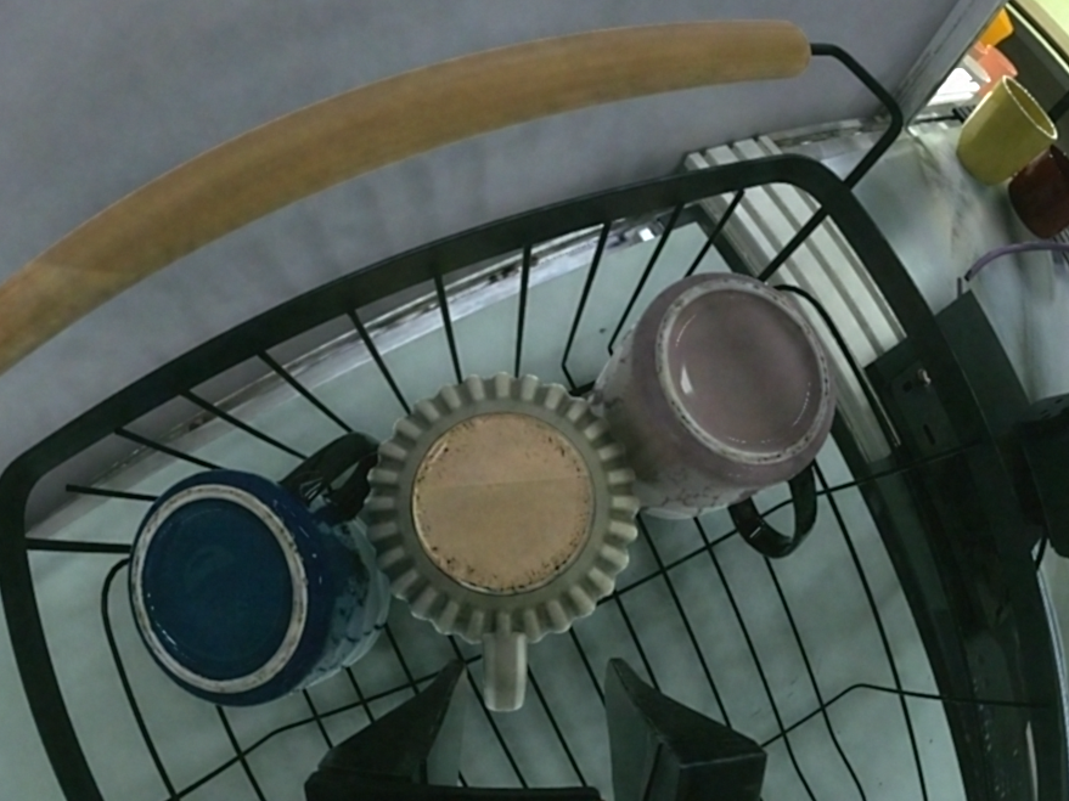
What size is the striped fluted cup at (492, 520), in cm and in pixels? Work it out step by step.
True size ~ 9.5 cm
Opposite edges: (416, 617), (587, 401)
Apparent size = sqrt((587 - 416)**2 + (617 - 401)**2) = 275 px
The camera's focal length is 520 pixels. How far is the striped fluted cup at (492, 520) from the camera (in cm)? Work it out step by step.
Distance from the camera = focal length * true size / apparent size = 520 * 9.5 / 275 = 18.0 cm
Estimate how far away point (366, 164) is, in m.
0.092
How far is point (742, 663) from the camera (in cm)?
24.6
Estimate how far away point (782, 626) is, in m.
0.251
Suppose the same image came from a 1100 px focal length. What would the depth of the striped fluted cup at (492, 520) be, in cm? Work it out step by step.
Distance from the camera = focal length * true size / apparent size = 1100 * 9.5 / 275 = 38.0 cm
